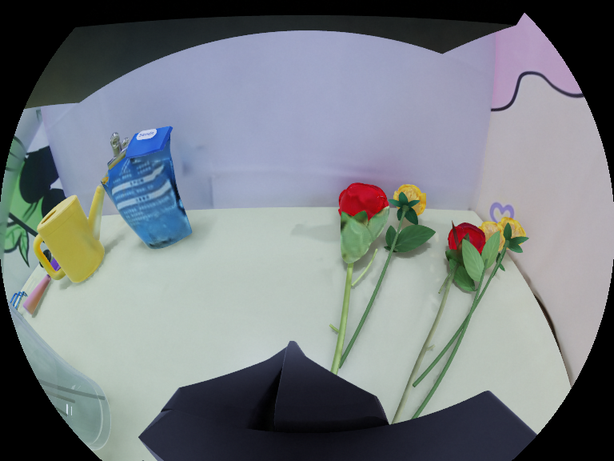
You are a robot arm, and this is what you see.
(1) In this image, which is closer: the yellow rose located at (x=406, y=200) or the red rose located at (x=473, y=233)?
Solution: the red rose
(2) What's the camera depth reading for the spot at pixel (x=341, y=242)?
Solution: 23.7cm
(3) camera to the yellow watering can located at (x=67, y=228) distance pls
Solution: 16.4cm
